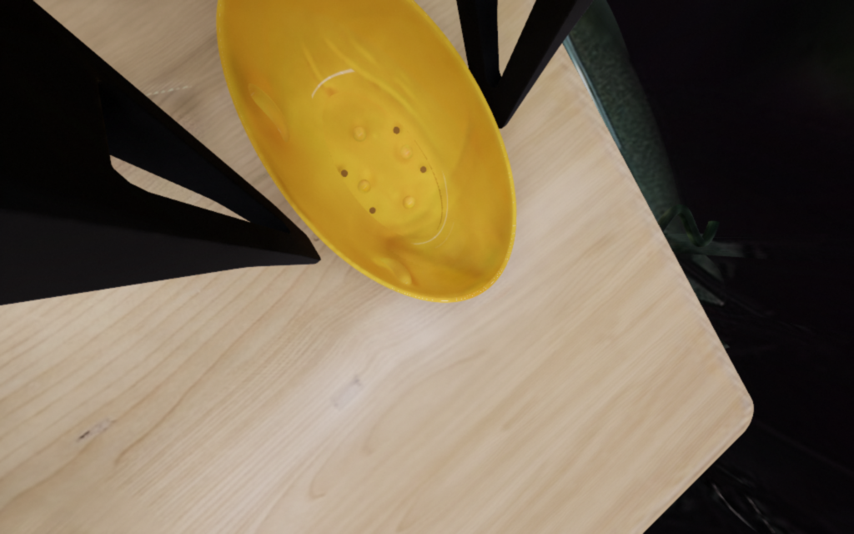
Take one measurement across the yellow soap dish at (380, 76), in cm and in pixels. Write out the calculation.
Physical size ≈ 7.8 cm
Edge pixels: (275, 184), (477, 83)
Size in pixels = √((477 - 275)² + (184 - 83)²) = 226 px
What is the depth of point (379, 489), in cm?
16.4
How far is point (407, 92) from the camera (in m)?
0.109
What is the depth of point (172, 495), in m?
0.141
